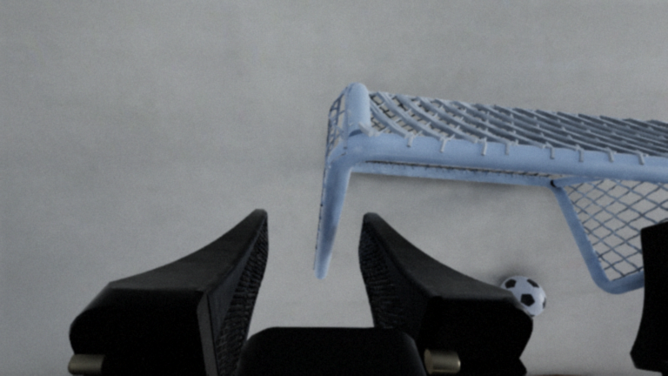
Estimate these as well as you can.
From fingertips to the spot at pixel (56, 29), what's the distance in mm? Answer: 235 mm
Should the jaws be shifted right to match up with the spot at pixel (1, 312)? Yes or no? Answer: no
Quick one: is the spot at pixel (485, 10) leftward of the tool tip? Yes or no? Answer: no
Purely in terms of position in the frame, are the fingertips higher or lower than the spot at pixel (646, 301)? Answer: higher
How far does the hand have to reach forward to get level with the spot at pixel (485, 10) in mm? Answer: 124 mm
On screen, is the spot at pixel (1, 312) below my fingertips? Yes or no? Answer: yes
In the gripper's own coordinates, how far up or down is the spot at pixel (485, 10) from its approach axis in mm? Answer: 103 mm up
